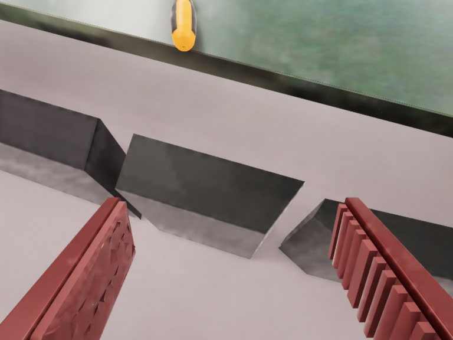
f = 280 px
Input: does the gripper's pointing line pass within 30 millimeters of point (232, 47)
Yes or no?
Output: no
Input: does the gripper's pointing line pass within 10 millimeters of point (252, 78)
Yes or no?
Output: no
Input: Range to point (232, 47)? Use millimeters. Number only.
Output: 264
